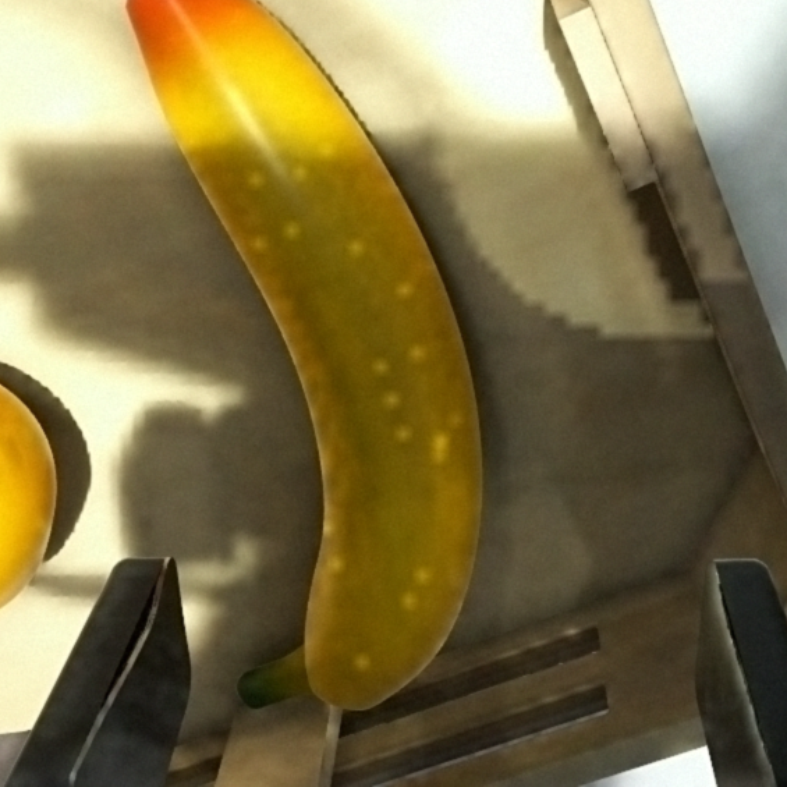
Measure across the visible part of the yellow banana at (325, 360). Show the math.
Actual size ≈ 15.1 cm
Endpoints: (269, 13), (381, 701)
Size in pixels = sqrt((381 - 269)^2 + (701 - 13)^2) = 697 px
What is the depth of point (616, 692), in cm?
25.0
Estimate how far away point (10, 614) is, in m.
0.283
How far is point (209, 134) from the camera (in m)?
0.199
